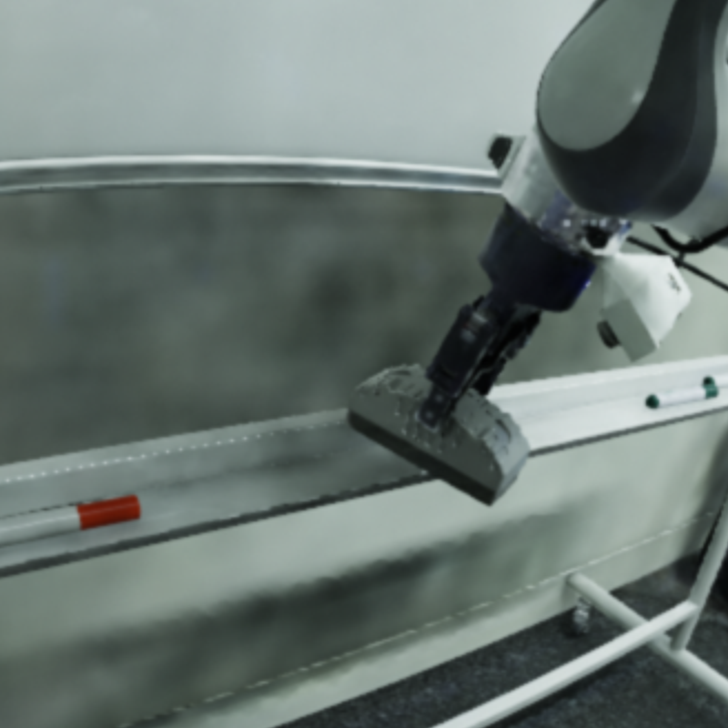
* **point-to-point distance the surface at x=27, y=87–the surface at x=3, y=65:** 0.019 m
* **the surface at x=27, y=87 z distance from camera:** 0.398 m
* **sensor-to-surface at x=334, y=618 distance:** 1.158 m
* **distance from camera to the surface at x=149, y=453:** 0.532 m
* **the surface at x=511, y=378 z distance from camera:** 1.206 m
